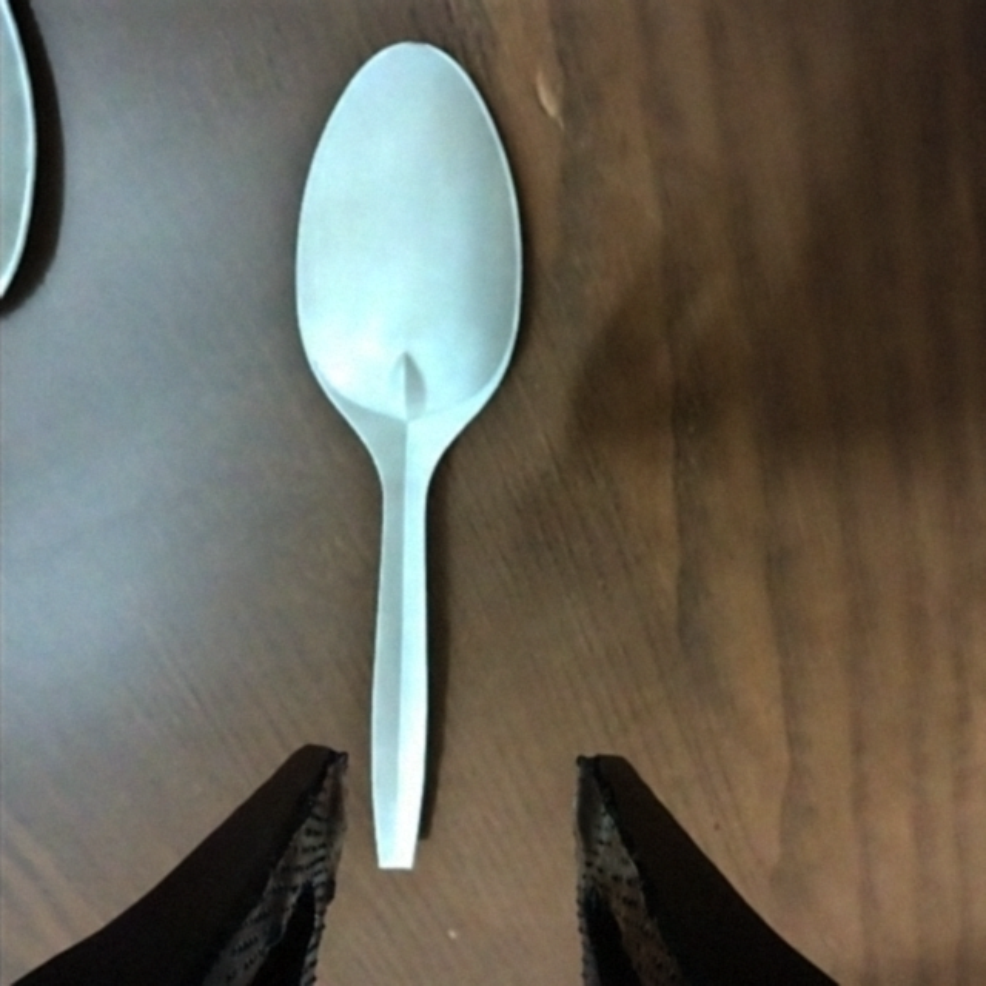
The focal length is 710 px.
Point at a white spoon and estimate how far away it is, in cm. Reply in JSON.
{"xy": [387, 202], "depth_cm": 10.6}
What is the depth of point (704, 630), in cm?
15.3
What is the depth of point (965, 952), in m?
0.200
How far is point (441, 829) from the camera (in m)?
0.173
